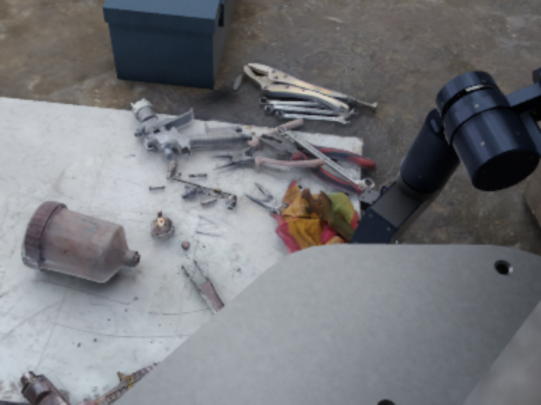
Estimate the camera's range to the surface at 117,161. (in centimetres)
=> 100
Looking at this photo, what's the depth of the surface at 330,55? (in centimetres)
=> 121
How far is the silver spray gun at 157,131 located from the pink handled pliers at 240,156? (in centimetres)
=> 15
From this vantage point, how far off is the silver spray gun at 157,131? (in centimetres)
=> 102
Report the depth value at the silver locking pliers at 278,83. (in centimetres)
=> 113
